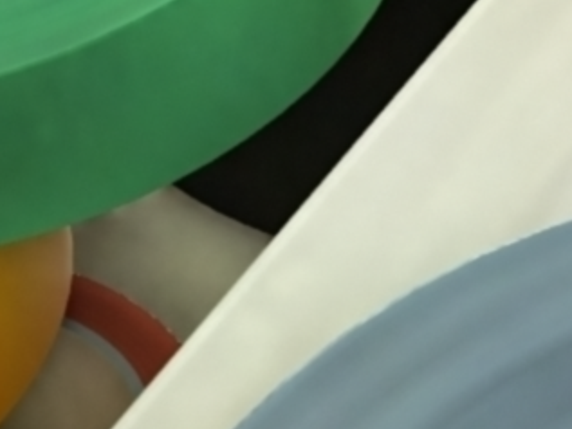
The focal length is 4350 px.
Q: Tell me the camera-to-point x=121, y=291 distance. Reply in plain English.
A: It's 56.8 centimeters away.
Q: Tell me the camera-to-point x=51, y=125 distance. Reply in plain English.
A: It's 47.9 centimeters away.
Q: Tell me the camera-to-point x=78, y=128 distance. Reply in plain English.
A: It's 48.0 centimeters away.
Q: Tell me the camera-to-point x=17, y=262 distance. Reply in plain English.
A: It's 50.4 centimeters away.
